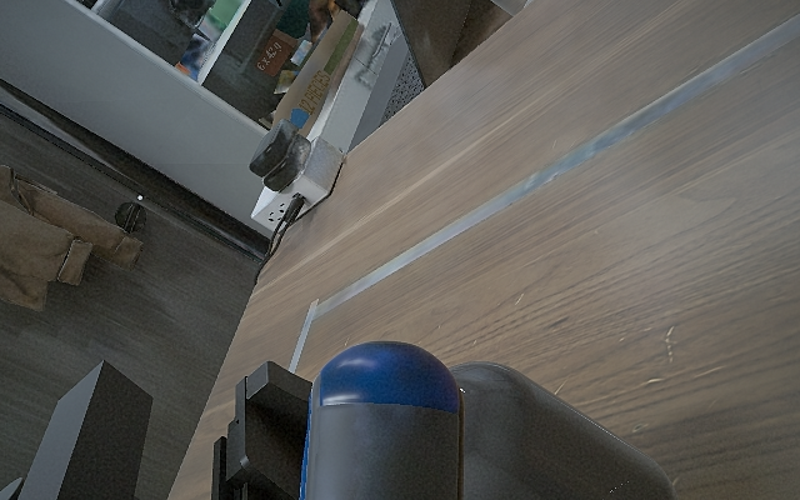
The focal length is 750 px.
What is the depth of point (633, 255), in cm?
41.5
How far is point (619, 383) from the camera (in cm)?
37.4
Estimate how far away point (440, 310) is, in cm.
55.8
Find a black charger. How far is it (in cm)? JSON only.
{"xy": [283, 134], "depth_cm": 91.2}
